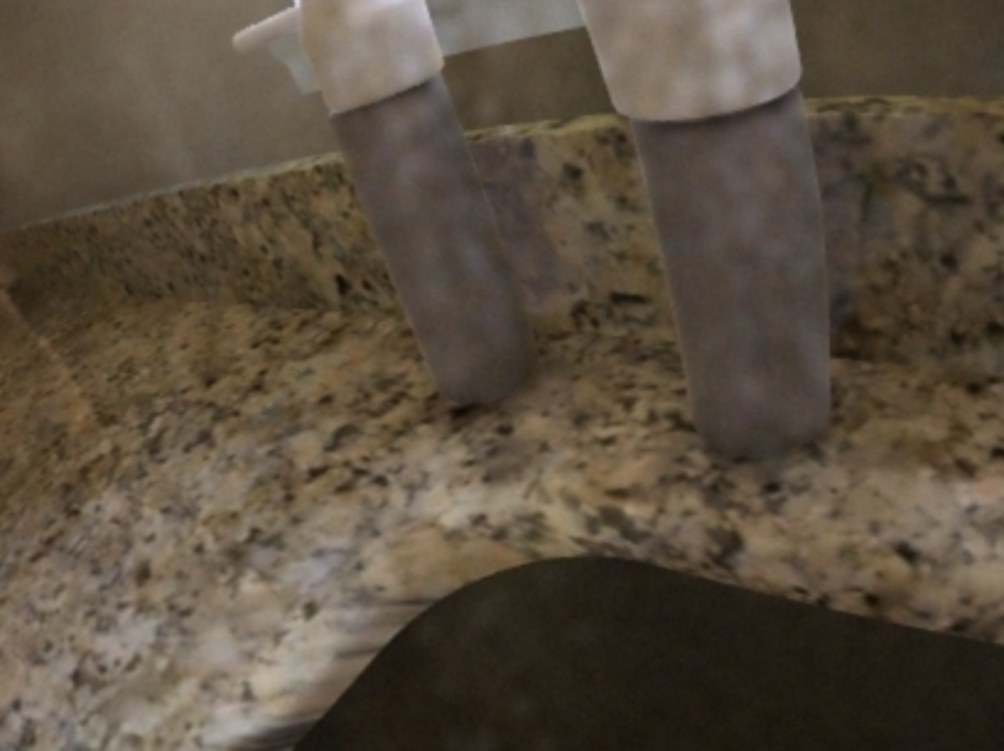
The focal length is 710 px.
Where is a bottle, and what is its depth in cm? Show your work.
Pixel: (433, 168)
Edges: (355, 189), (471, 150)
Span in pixels = sqrt((471 - 355)**2 + (189 - 150)**2) = 122 px
Actual span ~ 5.2 cm
Distance = focal length * actual span / span in pixels = 710 * 5.2 / 122 = 30.3 cm
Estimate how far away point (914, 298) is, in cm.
23.1
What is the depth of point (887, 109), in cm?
20.3
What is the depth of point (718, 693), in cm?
27.4
